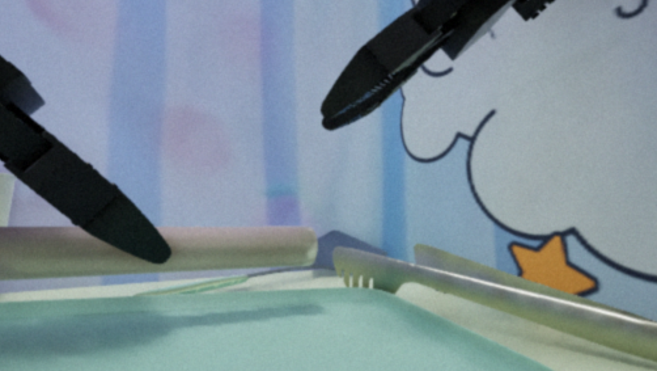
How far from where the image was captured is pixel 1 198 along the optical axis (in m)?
0.325

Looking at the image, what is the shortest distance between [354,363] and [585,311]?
145 mm

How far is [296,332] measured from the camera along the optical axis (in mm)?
251

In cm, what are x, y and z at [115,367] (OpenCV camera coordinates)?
(-10.2, 8.7, 19.0)

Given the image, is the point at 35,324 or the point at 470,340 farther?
the point at 35,324

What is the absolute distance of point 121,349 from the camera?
21.4 centimetres

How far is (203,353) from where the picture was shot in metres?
0.211

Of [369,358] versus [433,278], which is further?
[433,278]

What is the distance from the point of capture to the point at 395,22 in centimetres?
25.8

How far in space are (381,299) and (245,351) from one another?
0.144 meters

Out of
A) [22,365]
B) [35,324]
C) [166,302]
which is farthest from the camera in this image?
[166,302]

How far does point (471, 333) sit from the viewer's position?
223mm

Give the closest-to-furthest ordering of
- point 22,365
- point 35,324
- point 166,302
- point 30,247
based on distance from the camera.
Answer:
point 22,365 < point 30,247 < point 35,324 < point 166,302

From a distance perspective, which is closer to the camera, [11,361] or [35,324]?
[11,361]

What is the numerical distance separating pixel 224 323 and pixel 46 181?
13.8cm

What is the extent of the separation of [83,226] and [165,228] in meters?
0.058

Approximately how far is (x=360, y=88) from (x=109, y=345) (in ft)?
0.706

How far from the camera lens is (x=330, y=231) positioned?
576mm

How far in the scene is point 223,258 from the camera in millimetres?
268

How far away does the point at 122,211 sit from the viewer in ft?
0.707

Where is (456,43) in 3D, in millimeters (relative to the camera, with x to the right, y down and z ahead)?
(104, -116, 312)

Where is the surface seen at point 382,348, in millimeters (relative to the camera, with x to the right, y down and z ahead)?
(31, 92, 226)

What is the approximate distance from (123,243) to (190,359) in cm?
7.5
